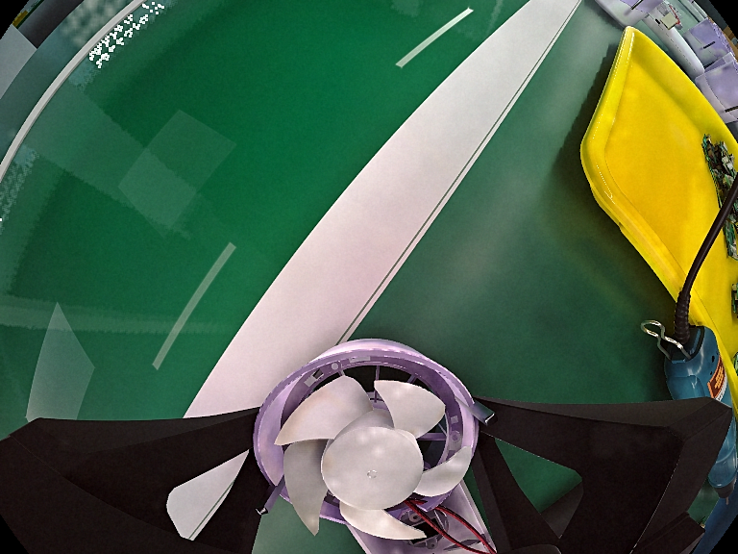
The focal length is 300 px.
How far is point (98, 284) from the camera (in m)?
0.126
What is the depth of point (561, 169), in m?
0.130
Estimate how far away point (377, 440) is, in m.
0.064
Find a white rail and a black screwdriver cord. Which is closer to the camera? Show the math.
White rail: at (448, 138), depth: about 13.2 cm
Black screwdriver cord: at (693, 272), depth: about 7.7 cm
Compare the depths: 7.7 < 13.2
Answer: black screwdriver cord
